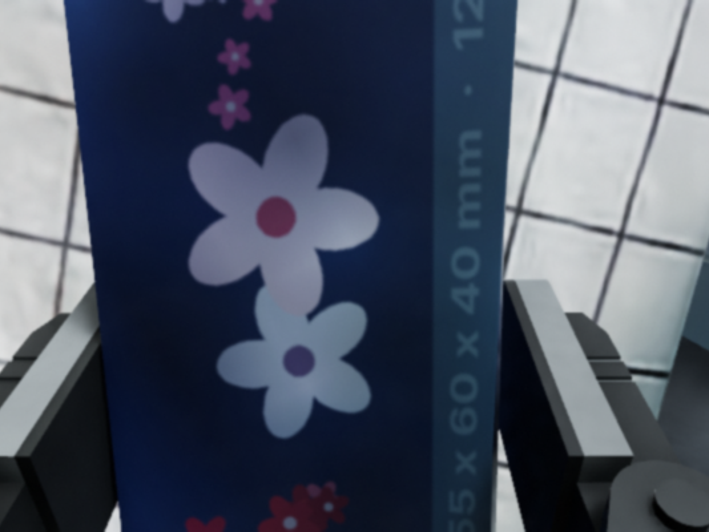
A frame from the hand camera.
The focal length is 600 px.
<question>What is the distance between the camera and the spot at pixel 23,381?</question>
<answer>72 millimeters</answer>
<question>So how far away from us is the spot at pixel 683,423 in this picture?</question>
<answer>297 millimeters</answer>
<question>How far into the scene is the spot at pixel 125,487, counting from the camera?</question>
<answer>81 millimeters</answer>
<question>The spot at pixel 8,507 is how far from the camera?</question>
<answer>62 millimeters</answer>
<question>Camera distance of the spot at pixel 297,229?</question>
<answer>75 millimeters</answer>
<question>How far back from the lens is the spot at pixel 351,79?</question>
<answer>71 millimeters</answer>
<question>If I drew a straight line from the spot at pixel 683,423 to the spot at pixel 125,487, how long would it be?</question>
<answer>295 millimeters</answer>
